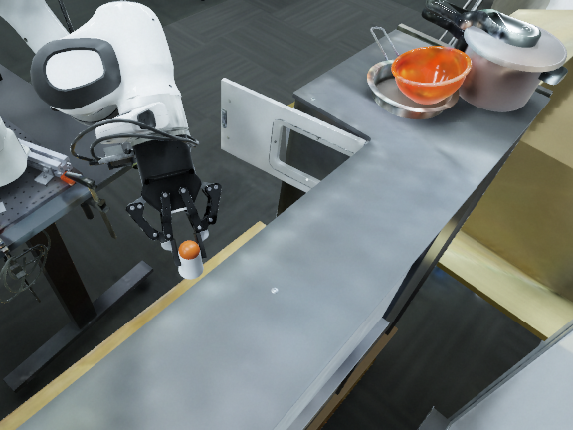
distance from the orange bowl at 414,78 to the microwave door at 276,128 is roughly 230 mm
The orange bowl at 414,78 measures 106 mm across.
